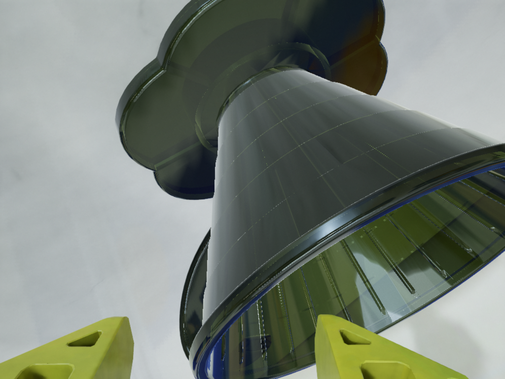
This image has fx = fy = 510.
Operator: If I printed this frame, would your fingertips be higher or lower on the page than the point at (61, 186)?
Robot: The fingertips are lower in the frame.
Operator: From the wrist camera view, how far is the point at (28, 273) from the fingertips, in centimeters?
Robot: Close to 12.0 cm.
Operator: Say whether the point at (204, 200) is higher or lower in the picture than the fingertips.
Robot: In the picture, the point at (204, 200) appears higher than the fingertips.
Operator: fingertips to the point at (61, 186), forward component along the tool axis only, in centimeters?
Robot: 6.0 cm forward.
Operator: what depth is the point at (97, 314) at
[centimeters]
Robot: The point at (97, 314) sits about 27.2 cm away.
